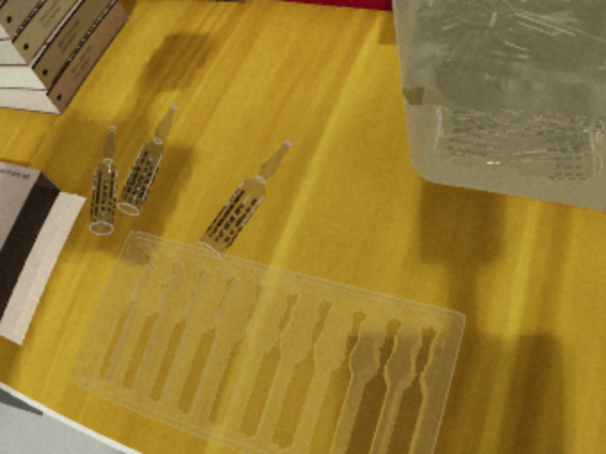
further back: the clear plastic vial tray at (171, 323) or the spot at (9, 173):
The spot at (9, 173).
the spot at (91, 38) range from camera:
0.399 m.
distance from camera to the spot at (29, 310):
0.310 m.
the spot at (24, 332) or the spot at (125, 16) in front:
The spot at (24, 332).
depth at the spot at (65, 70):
0.382 m.
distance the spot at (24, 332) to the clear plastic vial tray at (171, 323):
0.112 m.
